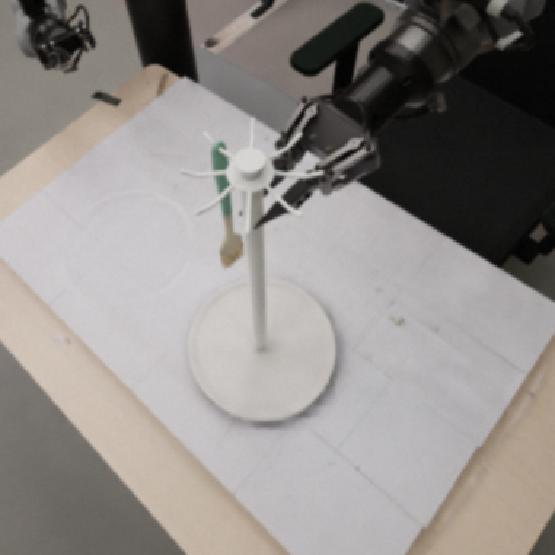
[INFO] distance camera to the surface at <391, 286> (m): 0.864
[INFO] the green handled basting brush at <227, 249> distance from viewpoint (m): 0.595
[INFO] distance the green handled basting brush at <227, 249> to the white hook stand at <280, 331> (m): 0.247
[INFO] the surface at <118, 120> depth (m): 1.048
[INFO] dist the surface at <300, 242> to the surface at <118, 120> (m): 0.461
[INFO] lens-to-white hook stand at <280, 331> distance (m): 0.811
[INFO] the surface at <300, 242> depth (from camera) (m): 0.898
